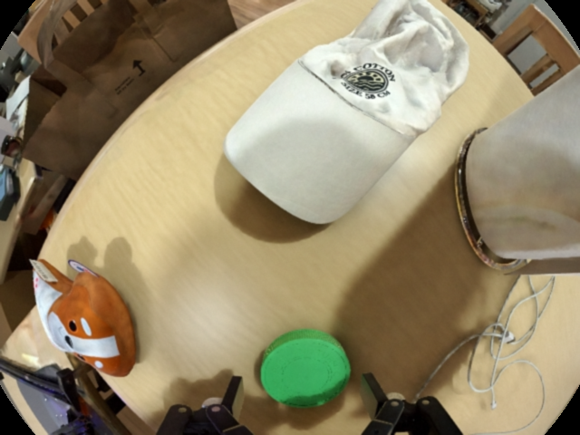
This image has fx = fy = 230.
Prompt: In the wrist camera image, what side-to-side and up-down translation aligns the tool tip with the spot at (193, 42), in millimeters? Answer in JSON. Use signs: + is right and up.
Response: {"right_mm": -126, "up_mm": 339}

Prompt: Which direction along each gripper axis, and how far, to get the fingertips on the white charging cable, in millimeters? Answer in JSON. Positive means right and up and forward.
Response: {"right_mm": 231, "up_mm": -8, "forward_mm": 5}

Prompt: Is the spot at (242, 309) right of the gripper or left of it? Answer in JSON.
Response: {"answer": "left"}

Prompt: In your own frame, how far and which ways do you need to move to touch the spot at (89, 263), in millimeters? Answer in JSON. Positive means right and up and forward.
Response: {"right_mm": -218, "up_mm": 78, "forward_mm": 18}

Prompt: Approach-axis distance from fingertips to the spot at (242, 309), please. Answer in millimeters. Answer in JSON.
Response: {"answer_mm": 18}

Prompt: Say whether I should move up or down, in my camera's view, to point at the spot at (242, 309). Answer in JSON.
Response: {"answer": "up"}

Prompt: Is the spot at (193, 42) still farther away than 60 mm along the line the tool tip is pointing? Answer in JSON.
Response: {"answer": false}

